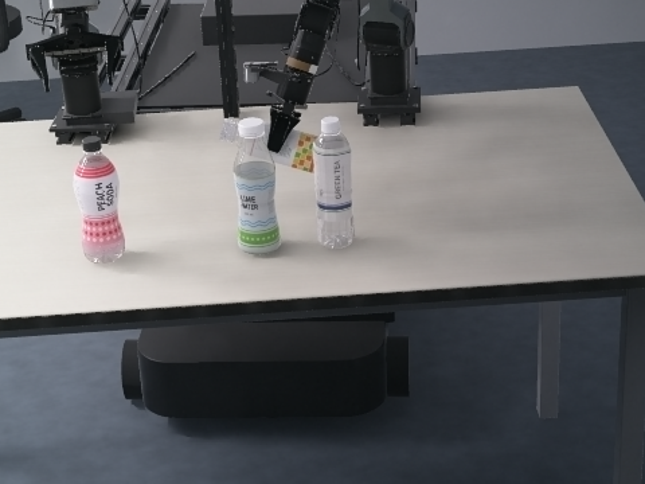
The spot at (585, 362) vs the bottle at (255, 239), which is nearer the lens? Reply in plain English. the bottle at (255, 239)
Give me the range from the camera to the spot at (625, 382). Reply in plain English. 2.63 m.
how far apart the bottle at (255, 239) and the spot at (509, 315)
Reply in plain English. Roughly 1.45 m in a straight line.
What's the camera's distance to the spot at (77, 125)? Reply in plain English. I'd say 3.07 m.
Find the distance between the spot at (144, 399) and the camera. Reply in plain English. It's about 3.51 m away.
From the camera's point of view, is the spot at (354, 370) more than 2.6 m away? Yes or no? yes
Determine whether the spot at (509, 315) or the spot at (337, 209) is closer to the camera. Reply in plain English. The spot at (337, 209) is the nearer one.
